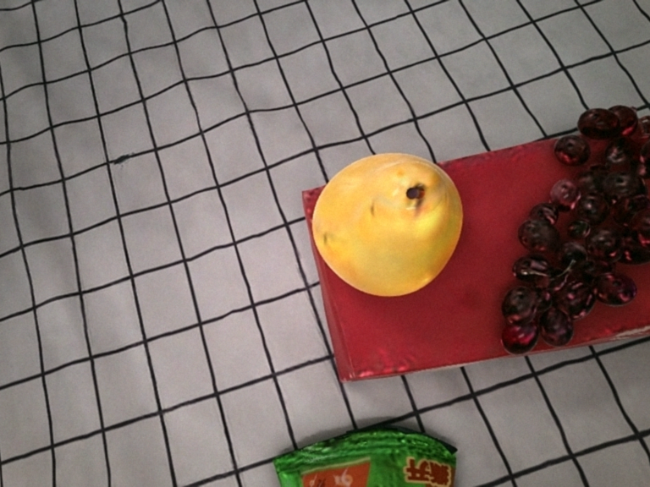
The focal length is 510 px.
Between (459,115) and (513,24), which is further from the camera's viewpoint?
(513,24)

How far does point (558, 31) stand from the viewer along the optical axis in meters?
0.395

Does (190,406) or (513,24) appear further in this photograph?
(513,24)

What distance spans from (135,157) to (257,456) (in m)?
0.235

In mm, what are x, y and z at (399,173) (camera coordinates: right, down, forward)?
(31, -29, 213)

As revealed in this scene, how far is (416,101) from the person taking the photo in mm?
382

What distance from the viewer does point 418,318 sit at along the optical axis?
28.8 centimetres

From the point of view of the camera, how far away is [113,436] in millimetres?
312

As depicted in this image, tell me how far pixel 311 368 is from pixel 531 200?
0.165 meters

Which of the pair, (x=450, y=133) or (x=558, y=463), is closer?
(x=558, y=463)

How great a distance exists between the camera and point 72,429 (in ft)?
1.044

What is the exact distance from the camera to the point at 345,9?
0.419 m

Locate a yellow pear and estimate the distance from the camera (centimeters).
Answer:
[393, 224], 21.4 centimeters

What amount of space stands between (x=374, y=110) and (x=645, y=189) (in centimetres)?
18.2

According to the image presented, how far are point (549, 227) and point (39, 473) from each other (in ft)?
1.101

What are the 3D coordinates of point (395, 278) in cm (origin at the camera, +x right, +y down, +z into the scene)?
(3.3, 1.7, 24.3)

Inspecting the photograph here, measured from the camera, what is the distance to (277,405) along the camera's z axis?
0.320 metres

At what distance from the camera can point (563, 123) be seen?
0.370m
